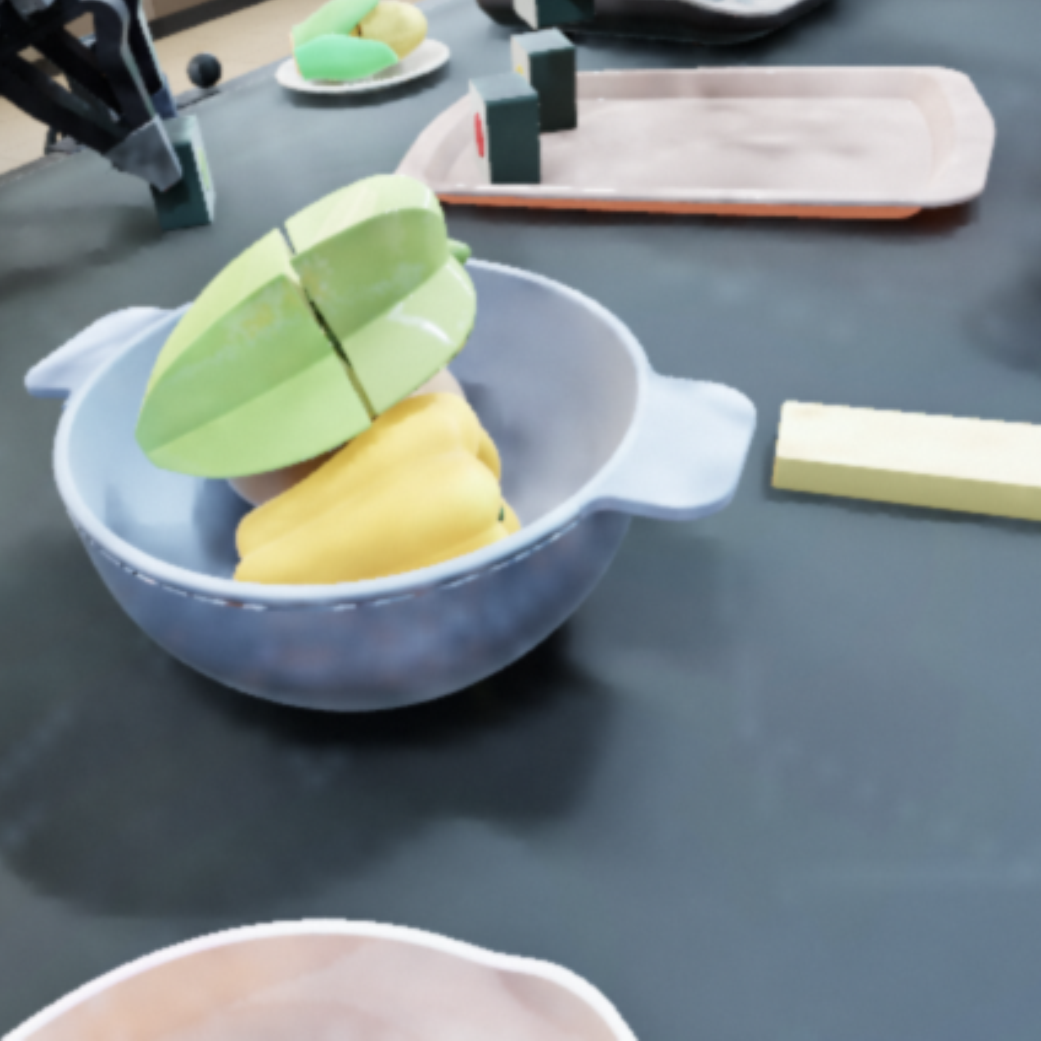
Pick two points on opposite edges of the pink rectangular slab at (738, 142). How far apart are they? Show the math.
Physical span ≈ 22.1 cm
Edges: (415, 142), (994, 142)
Apparent span = 994 - 415 = 579 px
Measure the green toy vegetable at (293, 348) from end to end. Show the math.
Physical span ≈ 7.4 cm
Edges: (144, 455), (448, 238)
Apparent span = √((448 - 144)² + (455 - 238)²) = 374 px
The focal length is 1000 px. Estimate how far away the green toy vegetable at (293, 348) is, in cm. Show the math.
Distance = focal length · physical span / apparent span = 1000 · 7.4 / 374 = 19.8 cm
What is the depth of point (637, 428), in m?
0.179
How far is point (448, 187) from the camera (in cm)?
39.6
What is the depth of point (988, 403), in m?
0.261
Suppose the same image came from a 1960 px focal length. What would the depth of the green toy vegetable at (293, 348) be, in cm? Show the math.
Distance = focal length · physical span / apparent span = 1960 · 7.4 / 374 = 38.8 cm
